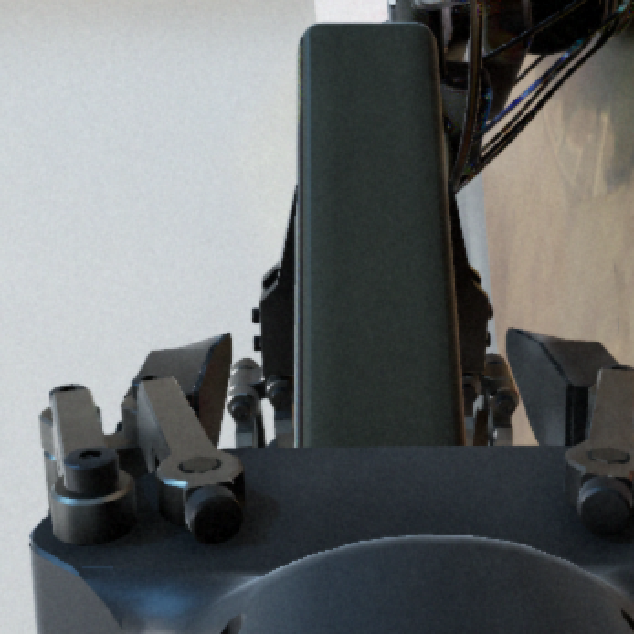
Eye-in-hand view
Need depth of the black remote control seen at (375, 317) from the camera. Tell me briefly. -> It's about 26.6 cm away.
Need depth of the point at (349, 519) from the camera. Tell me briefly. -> It's about 12.4 cm away.
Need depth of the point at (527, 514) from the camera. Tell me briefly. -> It's about 12.5 cm away.
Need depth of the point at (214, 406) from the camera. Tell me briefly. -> It's about 19.9 cm away.
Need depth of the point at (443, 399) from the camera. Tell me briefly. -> It's about 25.7 cm away.
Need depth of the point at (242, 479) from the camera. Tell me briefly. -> It's about 12.5 cm away.
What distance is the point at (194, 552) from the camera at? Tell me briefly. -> The depth is 11.7 cm.
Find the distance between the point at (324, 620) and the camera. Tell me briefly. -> I'd estimate 8.5 cm.
